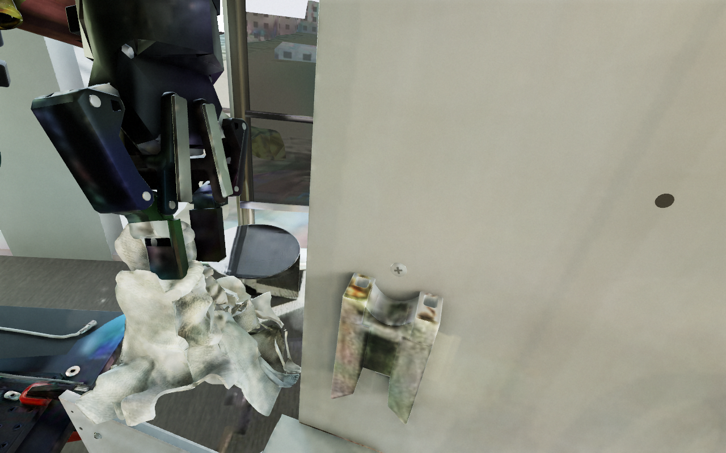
The camera sees the spot at <604, 393> at a depth of 167 mm.
Of the spot at <14, 449> and the white cloth @ <223, 321>, the more remote from the camera is the spot at <14, 449>.
The depth of the spot at <116, 123> is 166 mm.
Between the white cloth @ <223, 321> and the spot at <116, 123>, the distance is 149 mm.
In the depth comparison of the spot at <399, 439> and the spot at <247, 286>, the closer one is the spot at <399, 439>.
In this photo, of the spot at <54, 350> and the spot at <389, 445>, the more distant one is the spot at <54, 350>.
